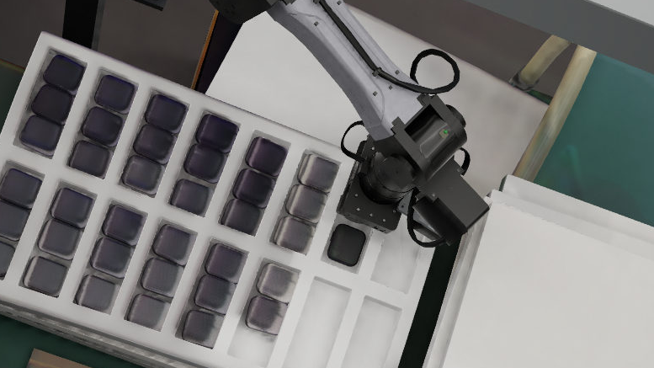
Would pixel x=491, y=186 be farther from the viewpoint than pixel x=226, y=251? (Y/N) Answer: Y
Let me know the depth of pixel x=486, y=180. In m, please. Answer: 2.40
More than 3 meters between the camera and pixel x=84, y=92? (Y/N) Answer: N
Say the depth of pixel x=381, y=105. In m, please. Answer: 1.68
Distance of pixel x=84, y=92 relative to pixel x=229, y=234 (m)? Answer: 0.23
What depth would a depth sensor at the camera report for pixel x=55, y=118 (m)? Answer: 1.91
Looking at this photo, what's the depth of pixel x=229, y=234 (m)? Answer: 1.91
